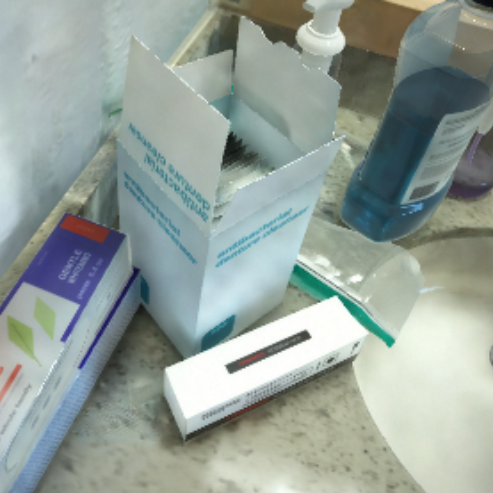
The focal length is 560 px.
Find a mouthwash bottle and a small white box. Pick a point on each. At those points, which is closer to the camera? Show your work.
Mouthwash bottle: at (399, 164), depth ~ 48.0 cm
Small white box: at (207, 374), depth ~ 40.1 cm
Compare the depths: 40.1 < 48.0
Closer to the camera: small white box
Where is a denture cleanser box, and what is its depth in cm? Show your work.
Position in the image: (178, 287)
Edges: (227, 49), (237, 334)
Apparent span = sqrt((237 - 227)**2 + (334 - 49)**2) = 285 px
Physical span ~ 21.8 cm
Distance = focal length * physical span / apparent span = 560 * 21.8 / 285 = 42.8 cm
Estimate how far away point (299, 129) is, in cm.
37.7
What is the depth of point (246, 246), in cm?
37.0
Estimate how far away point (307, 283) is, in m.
0.508
